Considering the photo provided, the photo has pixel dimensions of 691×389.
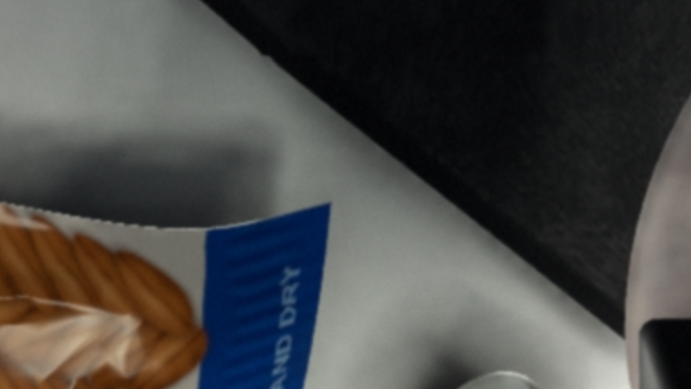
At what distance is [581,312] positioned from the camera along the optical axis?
30.5cm

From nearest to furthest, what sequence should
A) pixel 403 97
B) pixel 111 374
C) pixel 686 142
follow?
pixel 686 142, pixel 111 374, pixel 403 97

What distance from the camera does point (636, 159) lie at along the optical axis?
0.969 ft

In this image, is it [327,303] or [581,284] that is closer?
[327,303]

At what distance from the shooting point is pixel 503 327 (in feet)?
0.95

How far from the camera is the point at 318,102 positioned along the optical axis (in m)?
0.25

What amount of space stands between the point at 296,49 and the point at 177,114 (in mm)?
26

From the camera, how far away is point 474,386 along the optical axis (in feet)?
0.90

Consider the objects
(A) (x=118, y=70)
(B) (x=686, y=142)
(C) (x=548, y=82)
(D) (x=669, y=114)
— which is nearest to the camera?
(B) (x=686, y=142)

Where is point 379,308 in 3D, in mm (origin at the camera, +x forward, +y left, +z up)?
(266, -7, -23)

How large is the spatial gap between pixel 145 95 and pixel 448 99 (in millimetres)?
66

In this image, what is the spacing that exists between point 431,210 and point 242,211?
0.05m

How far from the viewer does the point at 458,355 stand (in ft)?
0.93

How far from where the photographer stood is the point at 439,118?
0.26 metres

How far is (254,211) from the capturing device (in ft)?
0.80

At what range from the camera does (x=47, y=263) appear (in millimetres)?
194

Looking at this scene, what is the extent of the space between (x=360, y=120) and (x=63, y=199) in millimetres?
60

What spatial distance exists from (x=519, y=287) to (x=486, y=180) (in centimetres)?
3.5

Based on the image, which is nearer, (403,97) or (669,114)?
(403,97)

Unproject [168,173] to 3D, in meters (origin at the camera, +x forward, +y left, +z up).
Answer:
(0.230, 0.031, 0.004)

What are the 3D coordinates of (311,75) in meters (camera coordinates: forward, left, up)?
(0.241, 0.006, 0.022)

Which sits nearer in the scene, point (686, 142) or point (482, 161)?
point (686, 142)

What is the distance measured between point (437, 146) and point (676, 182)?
90 mm
